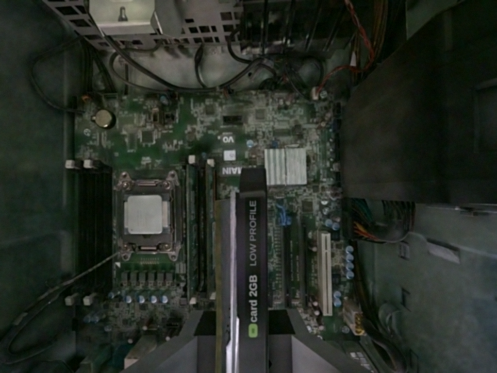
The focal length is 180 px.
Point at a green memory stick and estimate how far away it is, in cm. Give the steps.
Pixel: (191, 229)
Opposite edges: (191, 166), (192, 296)
Size in the image = √((192 - 191)² + (296 - 166)²) = 130 px
Real size ≈ 13.3 cm
Distance from the camera = focal length × real size / size in the image = 180 × 13.3 / 130 = 18.4 cm
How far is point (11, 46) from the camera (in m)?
0.162
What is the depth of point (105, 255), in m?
0.208
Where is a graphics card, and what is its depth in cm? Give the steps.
Pixel: (240, 245)
Opposite edges: (215, 270), (267, 269)
Size in the image = √((267 - 215)² + (270 - 269)²) = 52 px
Real size ≈ 1.6 cm
Distance from the camera = focal length × real size / size in the image = 180 × 1.6 / 52 = 5.5 cm
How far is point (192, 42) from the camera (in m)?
0.218
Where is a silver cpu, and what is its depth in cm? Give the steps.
Pixel: (139, 215)
Opposite edges: (124, 214), (170, 213)
Size in the image = √((170 - 124)² + (214 - 213)²) = 46 px
Real size ≈ 5.1 cm
Distance from the camera = focal length × real size / size in the image = 180 × 5.1 / 46 = 20.0 cm
